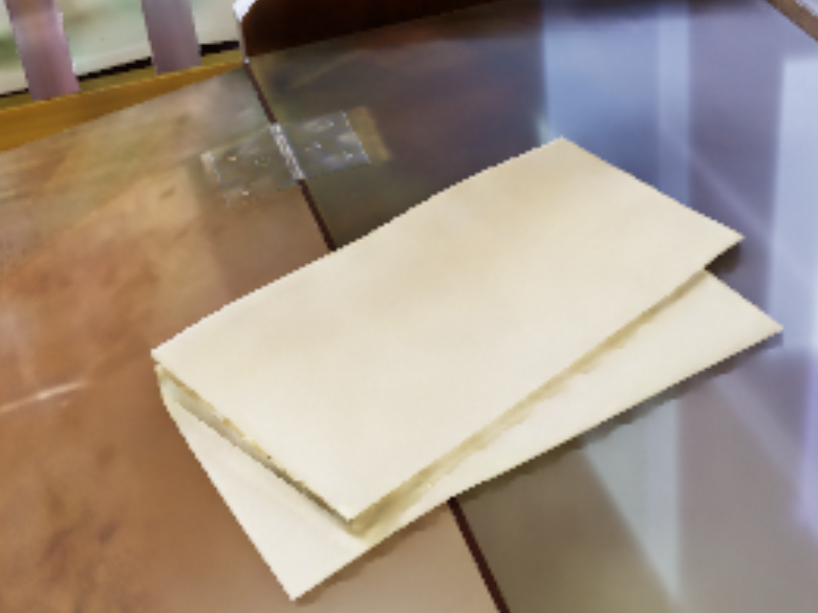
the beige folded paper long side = 18.1 cm
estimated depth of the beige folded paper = 39.8 cm
